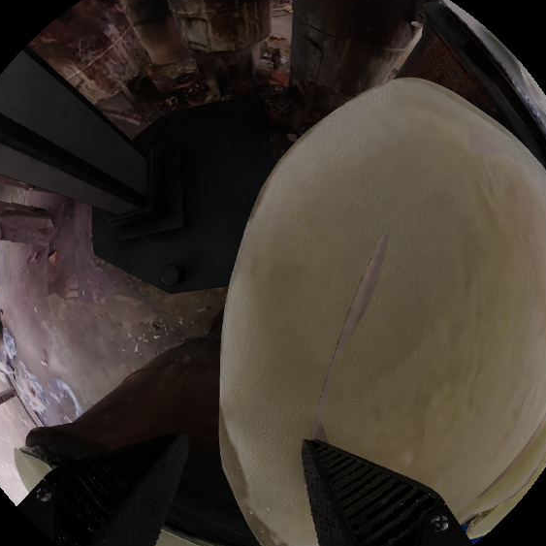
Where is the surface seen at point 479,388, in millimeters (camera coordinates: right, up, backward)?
(108, -58, -75)

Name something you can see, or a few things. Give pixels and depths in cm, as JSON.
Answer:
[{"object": "crumpled plastic sheet", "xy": [29, 387], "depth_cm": 80.2}, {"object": "brownish-pink block", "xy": [35, 228], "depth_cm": 69.4}]

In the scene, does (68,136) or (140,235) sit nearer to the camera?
(68,136)

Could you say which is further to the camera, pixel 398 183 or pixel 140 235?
pixel 140 235

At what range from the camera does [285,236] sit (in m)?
0.09

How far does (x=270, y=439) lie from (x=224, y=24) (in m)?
0.97

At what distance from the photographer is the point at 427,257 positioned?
0.08 metres

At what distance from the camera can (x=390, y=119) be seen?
0.08 meters

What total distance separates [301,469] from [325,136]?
153mm

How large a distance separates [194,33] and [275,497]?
1.07 metres

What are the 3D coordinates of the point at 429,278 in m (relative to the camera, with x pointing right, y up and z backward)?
(0.065, -0.002, -0.082)

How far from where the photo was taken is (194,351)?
482 mm

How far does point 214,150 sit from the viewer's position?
578mm

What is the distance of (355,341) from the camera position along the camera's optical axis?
3.30 inches

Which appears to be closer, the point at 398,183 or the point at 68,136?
the point at 398,183

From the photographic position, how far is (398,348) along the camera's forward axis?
0.264 feet

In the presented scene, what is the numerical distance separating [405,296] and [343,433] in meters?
0.07

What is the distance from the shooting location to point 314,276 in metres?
0.09
